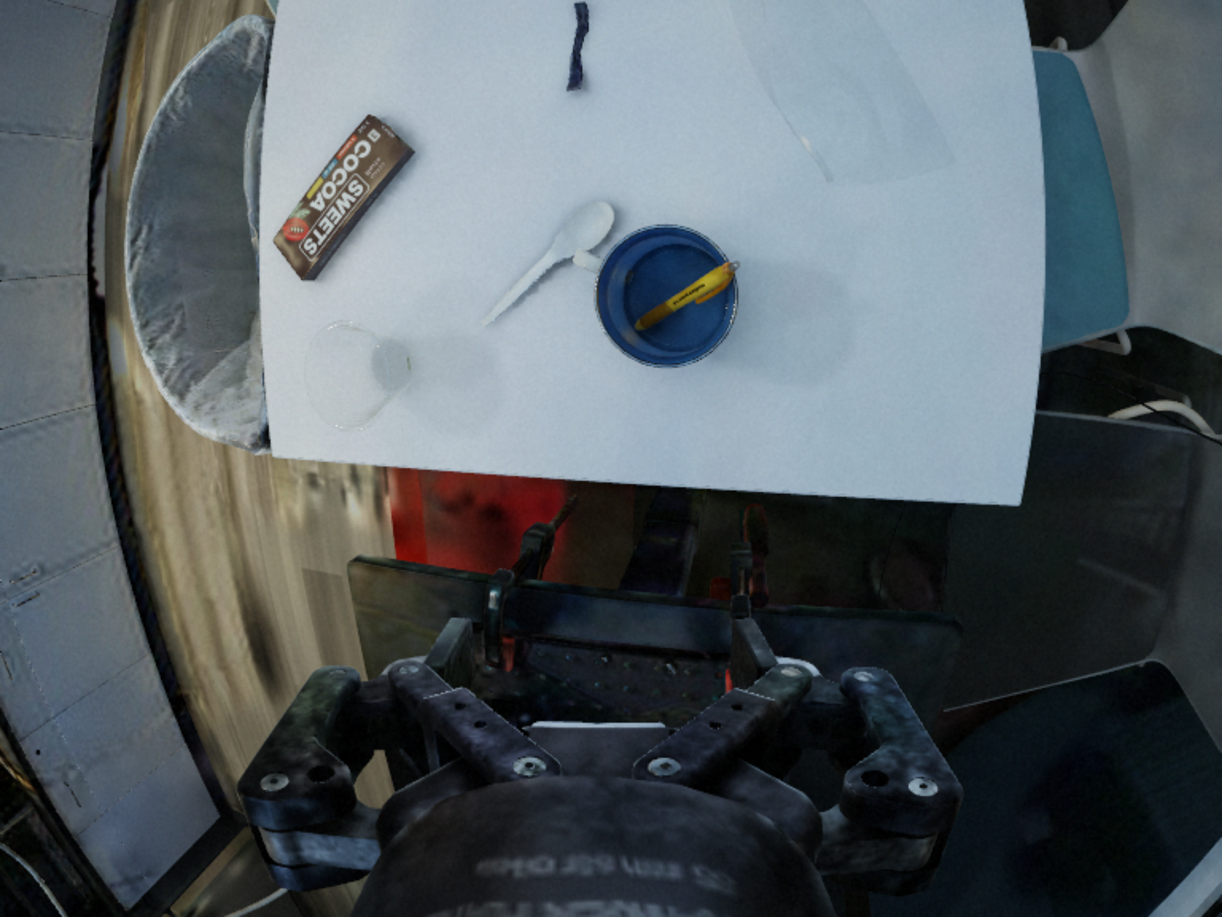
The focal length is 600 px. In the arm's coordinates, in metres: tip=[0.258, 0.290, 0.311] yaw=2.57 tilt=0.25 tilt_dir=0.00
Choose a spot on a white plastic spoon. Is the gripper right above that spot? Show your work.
White plastic spoon: pixel (597, 214)
Where the gripper would land: (684, 440)
Gap right in the picture ≈ -0.073 m
Gap up in the picture ≈ 0.188 m
Picture right, in the arm's axes = (cos(yaw), sin(yaw)) = (cos(2.57), sin(2.57)) = (-0.841, 0.541)
Picture up, in the arm's axes = (-sin(yaw), cos(yaw)) = (-0.541, -0.841)
Move = gap right * picture right + gap up * picture up = -0.073 * (-0.841, 0.541) + 0.188 * (-0.541, -0.841) = (-0.040, -0.198) m
Target = tip + move = (0.258, 0.290) + (-0.040, -0.198) = (0.218, 0.092) m
Length of the move = sqrt((-0.040)^2 + (-0.198)^2) = 0.202 m
Lined up (within 0.02 m)? 0.202 >= 0.02, so no
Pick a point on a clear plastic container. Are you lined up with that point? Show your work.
Clear plastic container: pixel (344, 397)
Where the gripper would land: (684, 440)
Gap right in the picture ≈ -0.304 m
Gap up in the picture ≈ 0.038 m
Picture right, in the arm's axes = (cos(yaw), sin(yaw)) = (cos(2.57), sin(2.57)) = (-0.841, 0.541)
Picture up, in the arm's axes = (-sin(yaw), cos(yaw)) = (-0.541, -0.841)
Move = gap right * picture right + gap up * picture up = -0.304 * (-0.841, 0.541) + 0.038 * (-0.541, -0.841) = (0.235, -0.196) m
Target = tip + move = (0.258, 0.290) + (0.235, -0.196) = (0.493, 0.094) m
Length of the move = sqrt(0.235^2 + (-0.196)^2) = 0.306 m
Lined up (within 0.02 m)? 0.306 >= 0.02, so no
